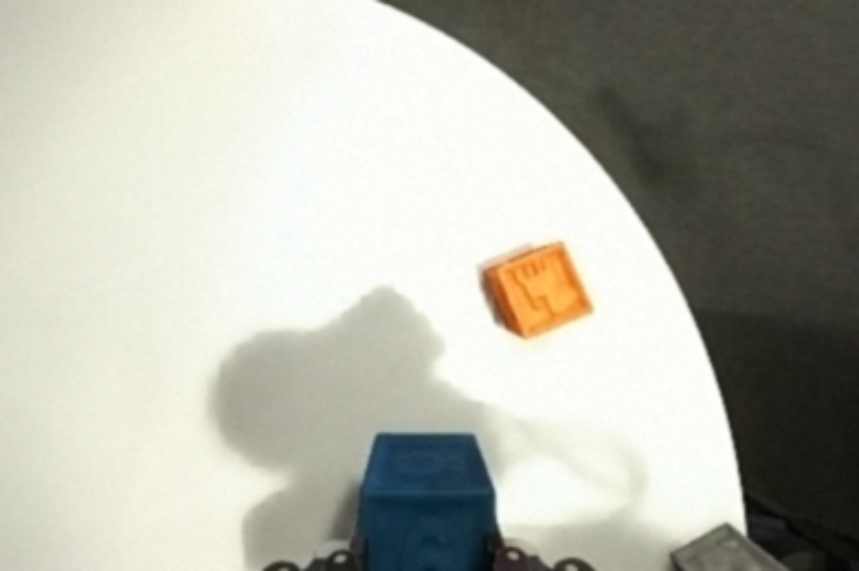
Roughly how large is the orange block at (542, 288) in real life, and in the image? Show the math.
True size ≈ 6.9 cm
Edge pixels: (496, 308), (578, 274)
Size in the image = √((578 - 496)² + (308 - 274)²) = 89 px
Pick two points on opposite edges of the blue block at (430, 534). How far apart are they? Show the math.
True size ≈ 5.0 cm
Edge pixels: (358, 534), (483, 534)
Size in the image = 483 - 358 = 125 px
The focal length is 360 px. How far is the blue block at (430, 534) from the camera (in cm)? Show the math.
Distance from the camera = focal length · true size / size in the image = 360 · 5.0 / 125 = 14.4 cm
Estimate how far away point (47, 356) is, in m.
0.294
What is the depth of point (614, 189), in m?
0.314
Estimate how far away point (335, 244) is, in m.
0.306
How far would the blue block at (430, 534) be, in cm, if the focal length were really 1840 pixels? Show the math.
Distance from the camera = focal length · true size / size in the image = 1840 · 5.0 / 125 = 73.6 cm
